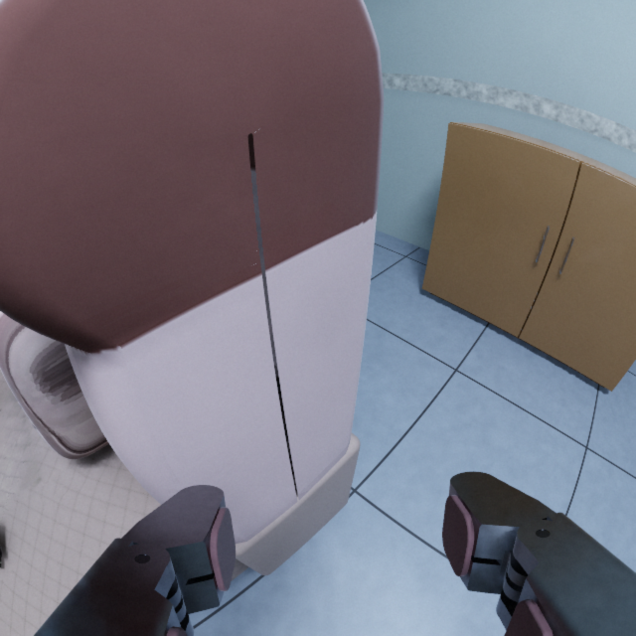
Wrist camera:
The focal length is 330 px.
How far back from the lens is the spot at pixel x=431, y=462?
A. 151.8 cm
B. 86.6 cm
C. 28.2 cm
D. 49.4 cm
B
depth of the spot at pixel x=379, y=495
A. 349.3 cm
B. 166.9 cm
C. 79.8 cm
C
Which is closer to where the photo was taken from, the spot at pixel x=602, y=90 or the spot at pixel x=356, y=301?
A. the spot at pixel x=602, y=90
B. the spot at pixel x=356, y=301
B
What distance is the spot at pixel x=584, y=533 from the camera at?
A. 19.4 cm
B. 9.0 cm
C. 6.1 cm
D. 13.2 cm
C
Tell me how far into the scene the spot at pixel x=179, y=469 sits, measured from the camera.
A. 22.9 cm
B. 98.8 cm
C. 47.6 cm
D. 205.1 cm
A
Quick one: depth of the spot at pixel x=391, y=290?
A. 153.6 cm
B. 219.4 cm
C. 107.5 cm
A
I'd like to know the distance between the spot at pixel x=431, y=462 and the spot at pixel x=584, y=533.
A. 91.8 cm
B. 27.6 cm
C. 50.3 cm
A
Judging from the image, how far is the spot at pixel x=379, y=495 from the spot at pixel x=602, y=90?
A. 345.1 cm
B. 175.2 cm
C. 679.7 cm
D. 1339.0 cm
B
